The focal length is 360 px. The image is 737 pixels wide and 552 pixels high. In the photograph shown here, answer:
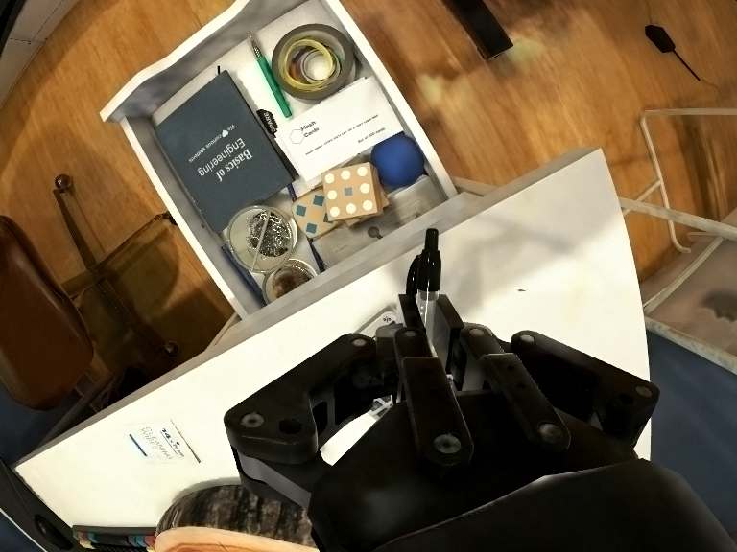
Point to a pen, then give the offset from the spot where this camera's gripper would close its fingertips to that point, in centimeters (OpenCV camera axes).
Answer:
(427, 289), offset (0.1, -1.2, -1.5)

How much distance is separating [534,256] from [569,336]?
0.261 feet

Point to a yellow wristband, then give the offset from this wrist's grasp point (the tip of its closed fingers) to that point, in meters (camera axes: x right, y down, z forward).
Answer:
[327, 55], offset (-0.074, -0.286, 0.205)

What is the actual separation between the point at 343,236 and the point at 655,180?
114.9 centimetres

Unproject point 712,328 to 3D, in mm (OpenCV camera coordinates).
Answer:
(834, 127, 575)

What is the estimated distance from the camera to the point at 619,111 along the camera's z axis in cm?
85.1

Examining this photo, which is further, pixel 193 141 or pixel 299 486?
pixel 193 141

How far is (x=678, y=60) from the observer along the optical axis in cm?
76.5

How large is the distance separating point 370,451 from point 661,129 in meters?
1.379

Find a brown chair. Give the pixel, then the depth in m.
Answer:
[36,347], 0.585 m

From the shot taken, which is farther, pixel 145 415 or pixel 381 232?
pixel 381 232

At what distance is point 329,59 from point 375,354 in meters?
0.391

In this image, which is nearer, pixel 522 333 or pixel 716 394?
pixel 522 333

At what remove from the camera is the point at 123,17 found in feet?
2.423

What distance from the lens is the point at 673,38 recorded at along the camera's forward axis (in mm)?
738

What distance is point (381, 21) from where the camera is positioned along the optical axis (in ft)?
2.596

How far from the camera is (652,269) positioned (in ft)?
3.357

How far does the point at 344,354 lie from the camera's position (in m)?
0.110

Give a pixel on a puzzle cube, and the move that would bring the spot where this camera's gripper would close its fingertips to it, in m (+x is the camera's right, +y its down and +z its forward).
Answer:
(347, 191), offset (-0.047, -0.109, 0.205)

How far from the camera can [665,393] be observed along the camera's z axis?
26.20 inches

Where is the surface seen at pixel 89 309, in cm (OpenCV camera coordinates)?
(-105.8, 12.6, 106.8)

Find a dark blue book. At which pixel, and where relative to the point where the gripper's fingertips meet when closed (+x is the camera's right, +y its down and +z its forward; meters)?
[205,138], offset (-0.236, -0.196, 0.237)
